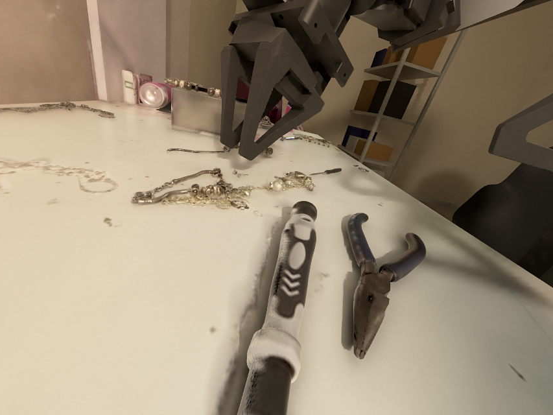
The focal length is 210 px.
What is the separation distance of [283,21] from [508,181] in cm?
143.1

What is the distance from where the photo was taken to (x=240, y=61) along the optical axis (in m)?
0.18

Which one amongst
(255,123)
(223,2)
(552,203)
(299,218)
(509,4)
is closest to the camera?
(299,218)

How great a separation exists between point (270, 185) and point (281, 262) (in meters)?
0.11

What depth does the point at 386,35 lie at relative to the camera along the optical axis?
0.32 meters

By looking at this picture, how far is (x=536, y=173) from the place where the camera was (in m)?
0.98

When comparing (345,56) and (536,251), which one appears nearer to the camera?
(345,56)

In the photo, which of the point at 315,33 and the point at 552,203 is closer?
the point at 315,33

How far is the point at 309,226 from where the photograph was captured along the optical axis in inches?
4.54

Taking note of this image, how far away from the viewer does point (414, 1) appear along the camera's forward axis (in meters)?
0.22

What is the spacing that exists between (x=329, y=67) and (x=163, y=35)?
0.63 m

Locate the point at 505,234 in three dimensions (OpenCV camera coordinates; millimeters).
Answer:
(1089, 128, 1035)

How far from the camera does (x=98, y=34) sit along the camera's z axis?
1.146 ft

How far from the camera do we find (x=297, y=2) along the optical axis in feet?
0.43

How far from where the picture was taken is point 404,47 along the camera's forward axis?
0.40 metres

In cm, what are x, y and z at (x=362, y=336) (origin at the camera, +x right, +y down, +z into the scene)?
(3.1, 4.7, 7.8)

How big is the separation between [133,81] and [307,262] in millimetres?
534
